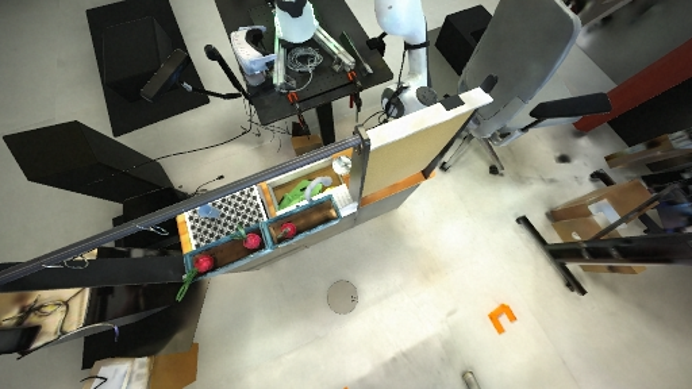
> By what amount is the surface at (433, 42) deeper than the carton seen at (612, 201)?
Approximately 28.2 inches
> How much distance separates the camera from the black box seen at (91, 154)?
Approximately 40.9 inches
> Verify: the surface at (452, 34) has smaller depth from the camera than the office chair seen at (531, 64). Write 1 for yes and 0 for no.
0
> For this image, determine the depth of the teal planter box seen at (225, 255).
Approximately 28.9 inches
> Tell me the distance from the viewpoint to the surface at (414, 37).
Approximately 22.3 inches
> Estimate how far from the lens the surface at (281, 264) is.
Approximately 53.8 inches
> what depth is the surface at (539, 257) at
Approximately 54.1 inches
